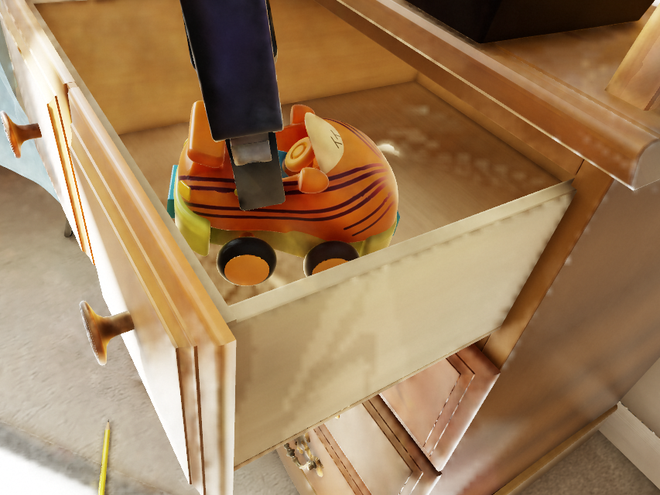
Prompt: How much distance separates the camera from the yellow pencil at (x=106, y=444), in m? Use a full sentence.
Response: The yellow pencil at (x=106, y=444) sits 0.864m from the camera.

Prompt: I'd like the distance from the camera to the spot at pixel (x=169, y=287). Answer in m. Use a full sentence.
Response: By my estimate, the spot at pixel (x=169, y=287) is 0.189m from the camera.

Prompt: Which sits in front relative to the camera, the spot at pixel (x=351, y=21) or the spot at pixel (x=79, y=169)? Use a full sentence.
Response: The nearer to the camera, of the spot at pixel (x=351, y=21) and the spot at pixel (x=79, y=169), is the spot at pixel (x=79, y=169).

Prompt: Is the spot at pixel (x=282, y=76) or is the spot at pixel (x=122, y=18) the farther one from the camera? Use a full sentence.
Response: Depth comparison of the spot at pixel (x=282, y=76) and the spot at pixel (x=122, y=18): the farther is the spot at pixel (x=282, y=76).

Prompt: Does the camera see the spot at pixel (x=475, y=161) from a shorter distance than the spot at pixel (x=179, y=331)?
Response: no

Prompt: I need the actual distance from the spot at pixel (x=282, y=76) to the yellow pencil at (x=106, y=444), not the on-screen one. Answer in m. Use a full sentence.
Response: The spot at pixel (x=282, y=76) and the yellow pencil at (x=106, y=444) are 0.676m apart.

